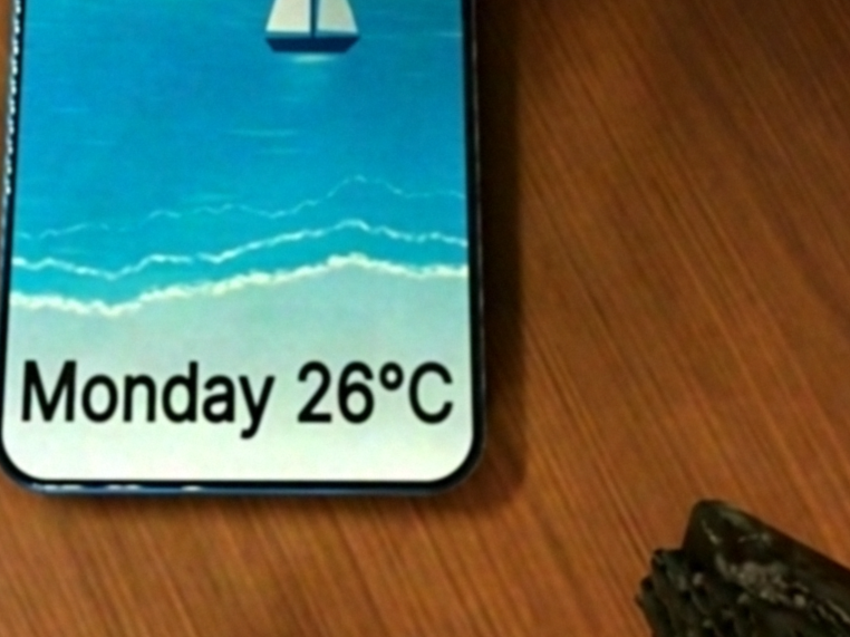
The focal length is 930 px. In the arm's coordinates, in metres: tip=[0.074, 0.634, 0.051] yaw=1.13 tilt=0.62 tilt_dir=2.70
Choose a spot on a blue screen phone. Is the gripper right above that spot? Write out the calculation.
Blue screen phone: at (141, 345)
Where the gripper would land: (239, 489)
Gap right in the image ≈ -0.016 m
Gap up in the image ≈ 0.021 m
Image right, in the arm's axes = (cos(yaw), sin(yaw)) = (cos(1.13), sin(1.13)) = (0.427, 0.904)
Image up, in the arm's axes = (-sin(yaw), cos(yaw)) = (-0.904, 0.427)
Move = gap right · image right + gap up · image up = -0.016 · (0.427, 0.904) + 0.021 · (-0.904, 0.427) = (-0.026, -0.005) m
Goal = tip + move = (0.074, 0.634) + (-0.026, -0.005) = (0.048, 0.629) m
Distance to move = √((-0.026)² + (-0.005)²) = 0.026 m
Lined up (within 0.02 m)? 0.026 ≥ 0.02, so no
